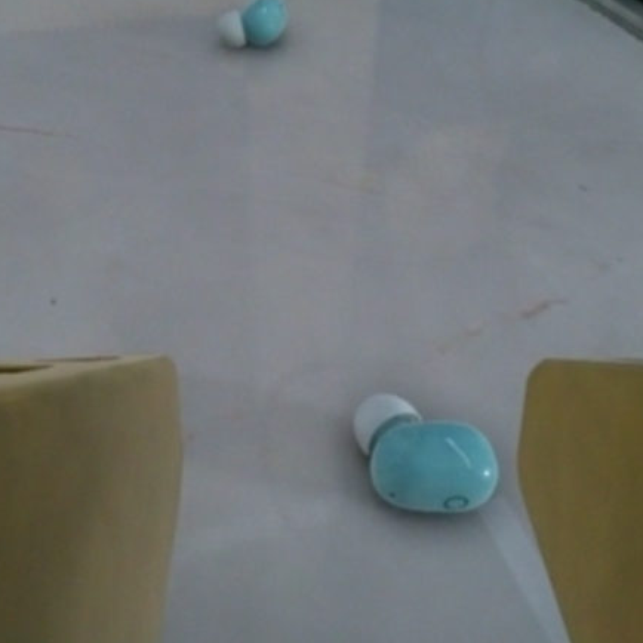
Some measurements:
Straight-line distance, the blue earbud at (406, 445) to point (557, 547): 2 in.
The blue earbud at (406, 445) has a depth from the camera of 5 in.
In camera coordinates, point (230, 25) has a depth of 10 in.
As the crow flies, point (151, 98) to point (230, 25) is 2 in.
